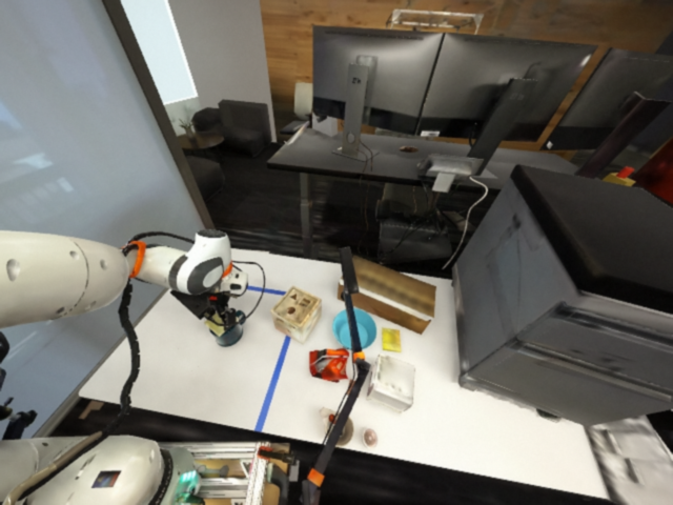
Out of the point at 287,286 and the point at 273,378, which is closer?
the point at 273,378

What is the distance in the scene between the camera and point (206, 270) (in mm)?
512

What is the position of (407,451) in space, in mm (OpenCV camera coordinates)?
(215, 605, 653)

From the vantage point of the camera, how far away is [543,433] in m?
0.71

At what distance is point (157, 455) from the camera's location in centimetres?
36.9

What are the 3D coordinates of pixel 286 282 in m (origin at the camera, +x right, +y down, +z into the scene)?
(-0.253, 0.152, 1.088)

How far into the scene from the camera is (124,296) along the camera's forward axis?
1.288 ft

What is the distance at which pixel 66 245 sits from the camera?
0.27 metres

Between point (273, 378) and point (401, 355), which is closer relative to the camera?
point (273, 378)

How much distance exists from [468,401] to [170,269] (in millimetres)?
1010

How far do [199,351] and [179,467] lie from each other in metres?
0.35

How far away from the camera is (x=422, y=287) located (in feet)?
3.13

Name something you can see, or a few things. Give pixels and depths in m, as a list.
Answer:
- white box (386,380): 0.663 m
- wooden shape sorter box (288,324): 0.808 m
- red snack bag (327,370): 0.745 m
- cardboard box (405,301): 0.879 m

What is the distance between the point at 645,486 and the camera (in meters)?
0.62

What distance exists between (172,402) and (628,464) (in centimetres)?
142.8

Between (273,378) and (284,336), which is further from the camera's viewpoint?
(284,336)

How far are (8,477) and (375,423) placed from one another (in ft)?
2.42

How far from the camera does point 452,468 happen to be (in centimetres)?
63.3
